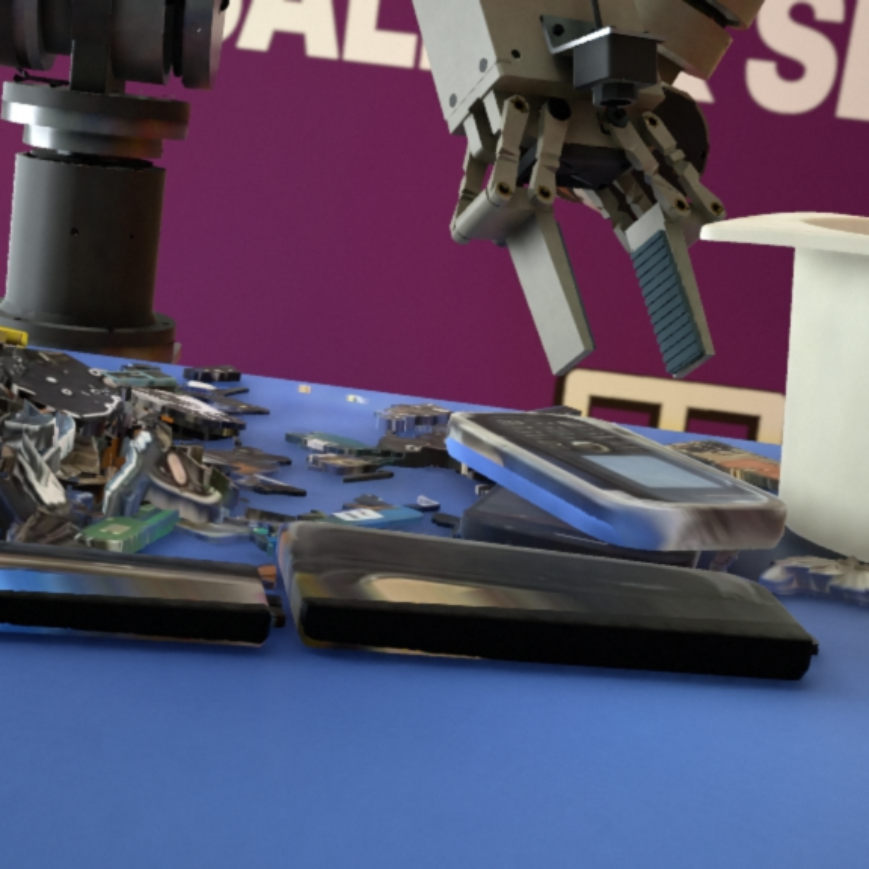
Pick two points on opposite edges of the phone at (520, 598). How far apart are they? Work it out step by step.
Physical span ≈ 13.0 cm
Opposite edges: (283, 582), (795, 618)
Apparent span = √((795 − 283)² + (618 − 582)²) = 513 px
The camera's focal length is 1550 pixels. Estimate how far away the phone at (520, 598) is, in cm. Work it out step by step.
Distance from the camera = focal length × physical span ÷ apparent span = 1550 × 13.0 ÷ 513 = 39.3 cm
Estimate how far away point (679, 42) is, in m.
0.840
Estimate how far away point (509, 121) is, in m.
0.582
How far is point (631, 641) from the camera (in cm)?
36.8
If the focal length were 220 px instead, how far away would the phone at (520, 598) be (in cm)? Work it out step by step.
Distance from the camera = focal length × physical span ÷ apparent span = 220 × 13.0 ÷ 513 = 5.6 cm
